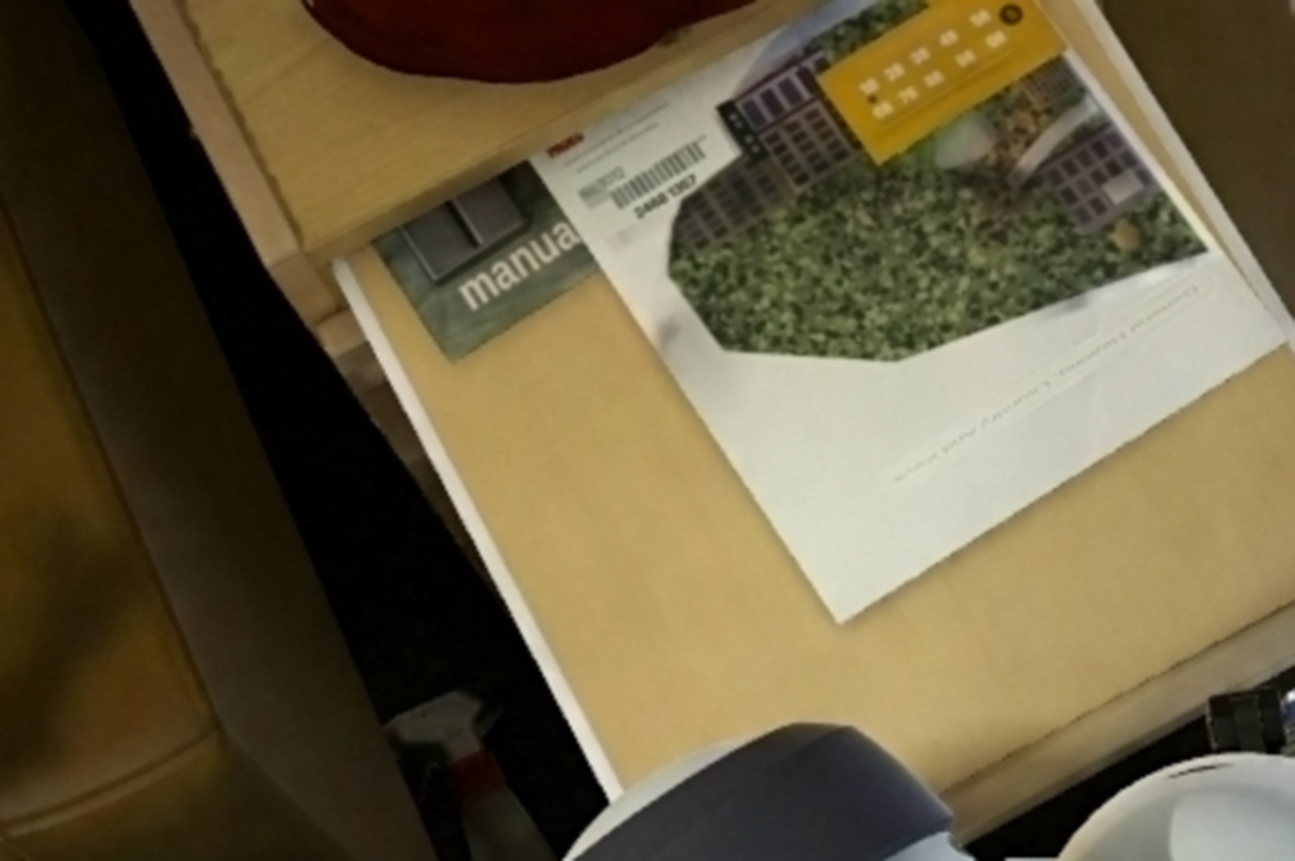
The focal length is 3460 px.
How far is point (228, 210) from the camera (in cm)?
228.6
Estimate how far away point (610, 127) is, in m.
1.510
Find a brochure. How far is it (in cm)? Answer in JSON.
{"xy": [1020, 268], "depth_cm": 147.6}
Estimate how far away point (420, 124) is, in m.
1.483
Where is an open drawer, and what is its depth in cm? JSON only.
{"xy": [1132, 618], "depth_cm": 142.6}
